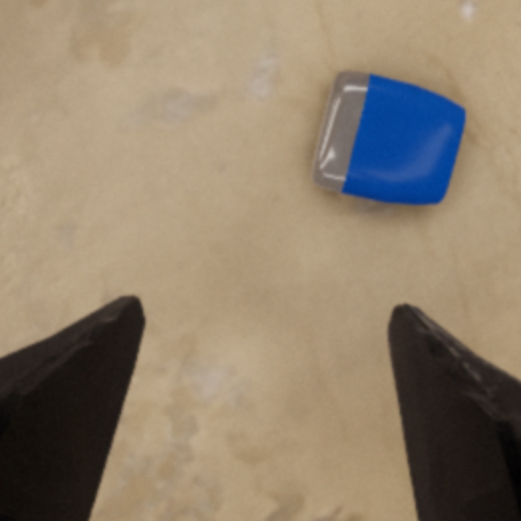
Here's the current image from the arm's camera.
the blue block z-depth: 8 in.
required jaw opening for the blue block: 2 in.
